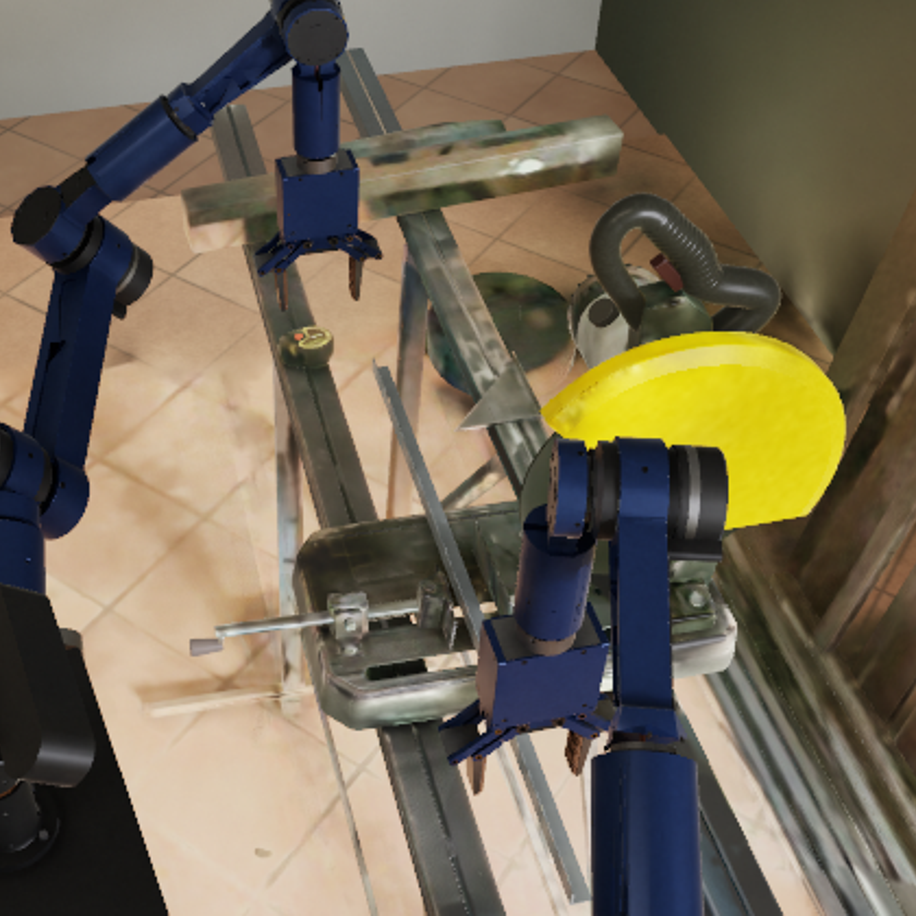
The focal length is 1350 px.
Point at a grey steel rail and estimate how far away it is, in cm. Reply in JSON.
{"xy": [448, 271], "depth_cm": 201.1}
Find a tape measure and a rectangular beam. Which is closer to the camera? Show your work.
Tape measure: at (319, 352), depth ≈ 183.9 cm
Rectangular beam: at (474, 179), depth ≈ 210.0 cm
Depths: 183.9 < 210.0
Answer: tape measure
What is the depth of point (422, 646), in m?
1.427
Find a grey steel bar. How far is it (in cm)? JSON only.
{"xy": [474, 620], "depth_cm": 144.7}
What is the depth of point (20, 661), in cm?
88.1
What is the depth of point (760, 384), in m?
1.192
